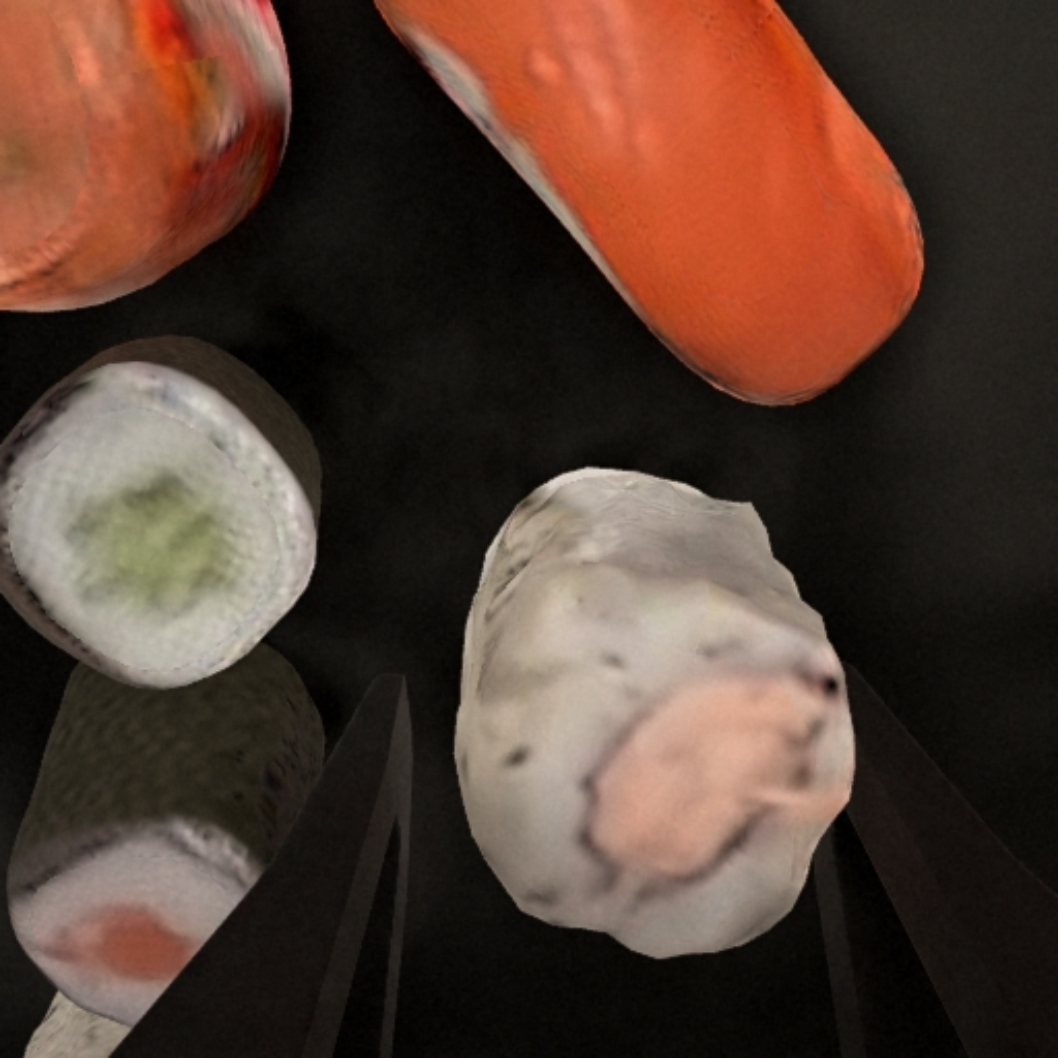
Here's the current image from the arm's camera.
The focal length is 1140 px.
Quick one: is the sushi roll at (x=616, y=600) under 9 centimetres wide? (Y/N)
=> Y.
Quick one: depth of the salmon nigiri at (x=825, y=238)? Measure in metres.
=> 0.101 metres.
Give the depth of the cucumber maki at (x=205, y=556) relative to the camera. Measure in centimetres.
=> 10.3 centimetres.
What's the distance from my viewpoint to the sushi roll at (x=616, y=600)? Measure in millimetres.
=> 102 millimetres.
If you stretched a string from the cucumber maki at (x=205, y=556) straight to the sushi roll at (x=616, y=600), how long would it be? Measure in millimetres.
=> 37 millimetres.
